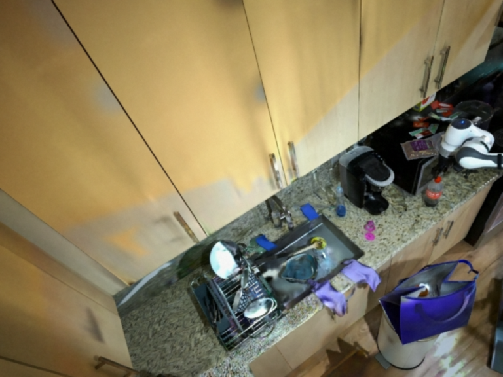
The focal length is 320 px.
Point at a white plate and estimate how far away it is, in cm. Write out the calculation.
Position in the image: (219, 262)
Edges: (225, 239), (225, 278)
Size in pixels = 278 − 239 = 39 px
Actual size ≈ 20.3 cm
Distance from the camera = focal length × actual size / size in pixels = 320 × 20.3 / 39 = 166.6 cm
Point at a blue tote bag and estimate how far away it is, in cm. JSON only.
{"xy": [450, 306], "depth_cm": 140.7}
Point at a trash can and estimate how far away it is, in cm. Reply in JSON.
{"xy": [403, 357], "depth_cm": 186.3}
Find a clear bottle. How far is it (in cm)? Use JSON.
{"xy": [341, 209], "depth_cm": 184.2}
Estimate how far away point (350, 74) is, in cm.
117.5
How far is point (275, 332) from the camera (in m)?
1.576
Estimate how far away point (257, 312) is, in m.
1.537
